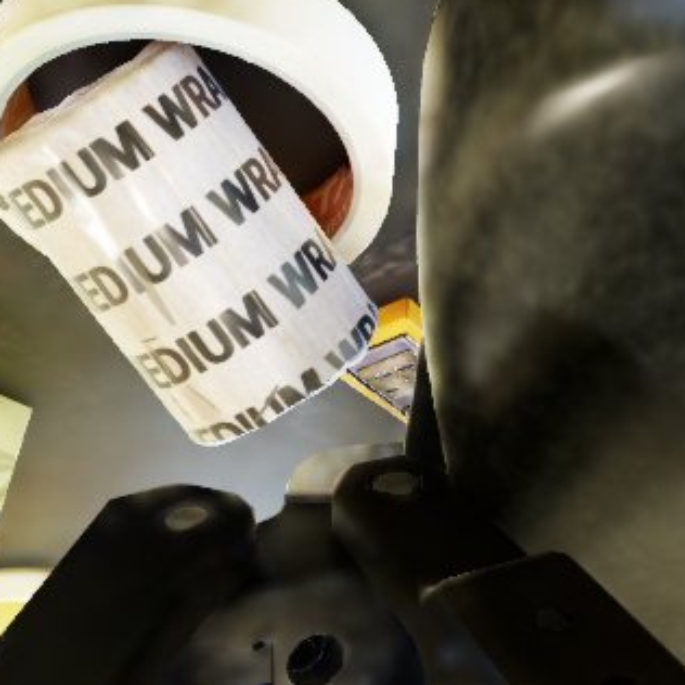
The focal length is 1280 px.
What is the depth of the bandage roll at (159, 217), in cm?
26.0
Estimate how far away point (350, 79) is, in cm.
26.9
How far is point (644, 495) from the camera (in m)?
0.10
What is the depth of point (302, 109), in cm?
30.3
